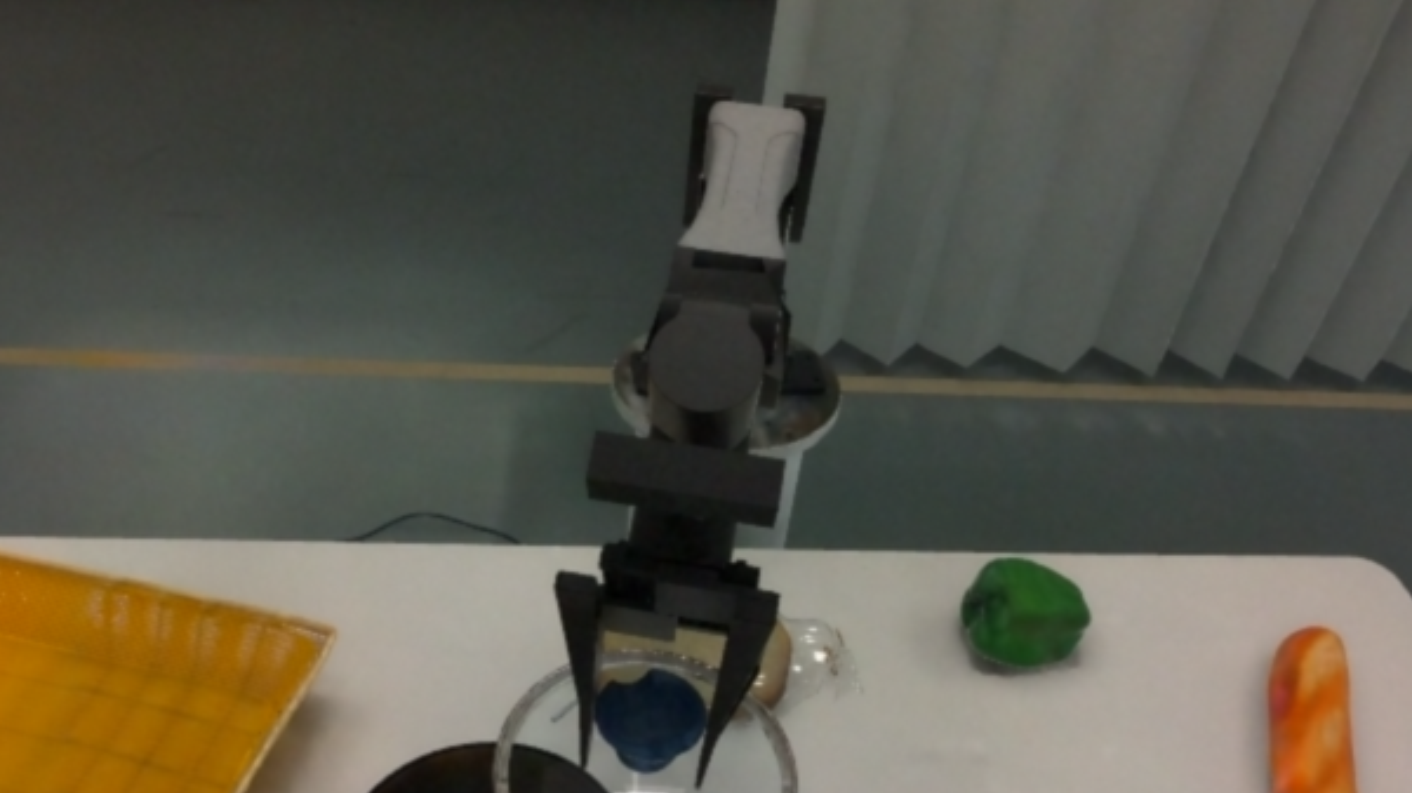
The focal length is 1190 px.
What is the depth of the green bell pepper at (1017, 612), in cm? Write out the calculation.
Real span ≈ 9.8 cm
Opposite edges: (969, 586), (1077, 646)
Span in pixels = √((1077 - 969)² + (646 - 586)²) = 124 px
Depth = focal length · real span / span in pixels = 1190 · 9.8 / 124 = 94.0 cm
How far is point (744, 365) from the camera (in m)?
0.58
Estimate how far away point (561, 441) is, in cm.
237.2
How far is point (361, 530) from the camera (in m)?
2.14
